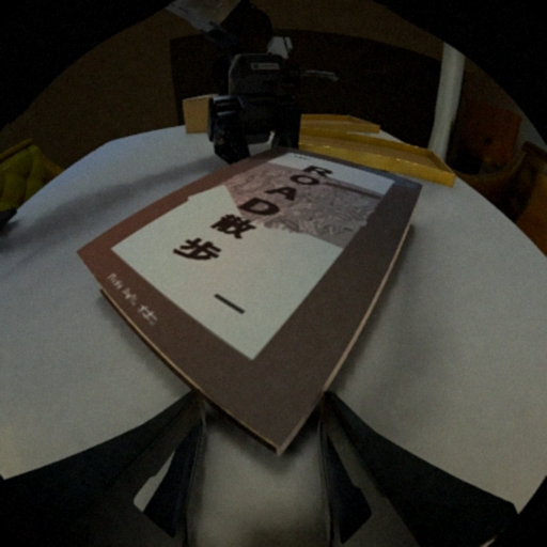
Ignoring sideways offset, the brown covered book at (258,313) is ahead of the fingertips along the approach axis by 1 centimetre.
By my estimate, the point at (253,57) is 16 centimetres from the camera.
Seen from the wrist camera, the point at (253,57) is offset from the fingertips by 1 centimetre left.
